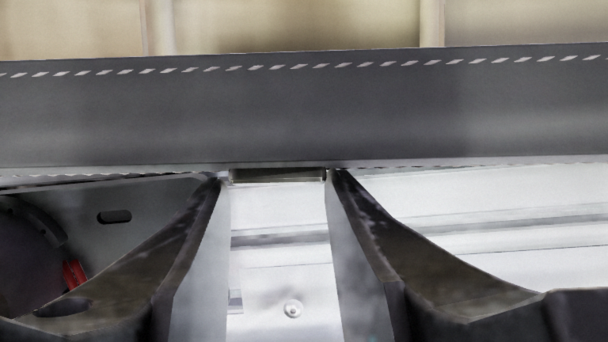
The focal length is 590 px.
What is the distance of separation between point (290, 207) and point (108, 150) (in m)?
0.154

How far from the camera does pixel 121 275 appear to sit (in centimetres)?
8.8

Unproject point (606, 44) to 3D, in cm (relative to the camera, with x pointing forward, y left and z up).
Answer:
(12.2, -6.3, 2.6)

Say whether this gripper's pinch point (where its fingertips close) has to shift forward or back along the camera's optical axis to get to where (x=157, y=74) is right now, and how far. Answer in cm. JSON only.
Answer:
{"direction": "back", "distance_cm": 1.9}

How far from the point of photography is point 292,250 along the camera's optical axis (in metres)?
0.278

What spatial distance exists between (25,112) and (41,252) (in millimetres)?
137

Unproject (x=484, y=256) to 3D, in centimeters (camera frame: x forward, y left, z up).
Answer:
(27.3, -8.4, -4.0)

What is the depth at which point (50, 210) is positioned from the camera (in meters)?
0.261

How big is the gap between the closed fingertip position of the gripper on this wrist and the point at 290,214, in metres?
0.131

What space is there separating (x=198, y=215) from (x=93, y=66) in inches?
1.64

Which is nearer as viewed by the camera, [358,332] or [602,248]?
[358,332]

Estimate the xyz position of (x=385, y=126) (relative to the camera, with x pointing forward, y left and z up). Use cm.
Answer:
(12.3, -1.7, 0.9)

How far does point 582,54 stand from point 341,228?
62 mm

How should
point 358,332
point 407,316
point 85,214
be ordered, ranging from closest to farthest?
point 407,316, point 358,332, point 85,214

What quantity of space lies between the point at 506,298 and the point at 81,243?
0.757 ft

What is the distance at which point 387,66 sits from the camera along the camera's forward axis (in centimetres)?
12.4

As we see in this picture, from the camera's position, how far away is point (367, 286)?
0.093 metres

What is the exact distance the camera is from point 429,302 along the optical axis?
0.230ft

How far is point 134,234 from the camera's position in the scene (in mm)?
262

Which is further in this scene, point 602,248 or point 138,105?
point 602,248

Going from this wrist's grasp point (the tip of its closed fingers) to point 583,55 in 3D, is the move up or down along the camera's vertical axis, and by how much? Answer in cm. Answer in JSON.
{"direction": "up", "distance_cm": 2.3}

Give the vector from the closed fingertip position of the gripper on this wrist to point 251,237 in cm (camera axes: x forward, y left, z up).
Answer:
(14.2, 1.9, -3.4)

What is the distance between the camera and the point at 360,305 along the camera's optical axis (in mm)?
103

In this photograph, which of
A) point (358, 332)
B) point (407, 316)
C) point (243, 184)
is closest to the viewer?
point (407, 316)

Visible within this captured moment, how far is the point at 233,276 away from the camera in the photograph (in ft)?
0.925

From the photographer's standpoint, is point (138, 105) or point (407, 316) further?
point (138, 105)
